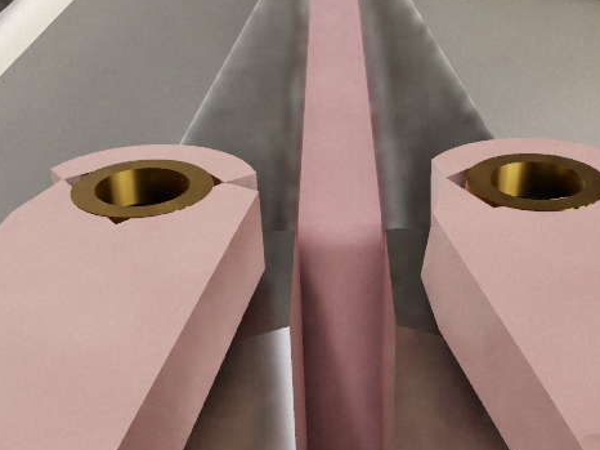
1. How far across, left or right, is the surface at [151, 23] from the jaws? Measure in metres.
left: 0.03 m
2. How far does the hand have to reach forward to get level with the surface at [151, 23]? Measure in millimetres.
approx. 48 mm
